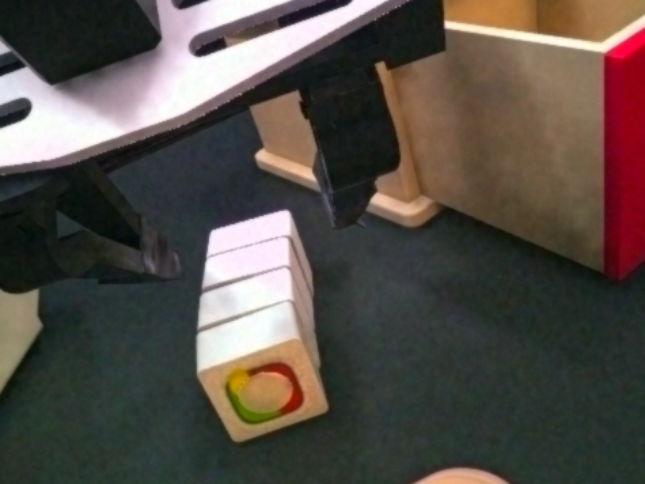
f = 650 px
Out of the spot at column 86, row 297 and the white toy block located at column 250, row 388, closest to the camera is the white toy block located at column 250, row 388.
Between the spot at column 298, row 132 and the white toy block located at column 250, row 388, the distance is 0.184 metres.
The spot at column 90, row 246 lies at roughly 0.199 metres from the camera.
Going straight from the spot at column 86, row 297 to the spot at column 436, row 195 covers 0.194 metres.
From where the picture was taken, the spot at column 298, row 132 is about 0.368 metres away.
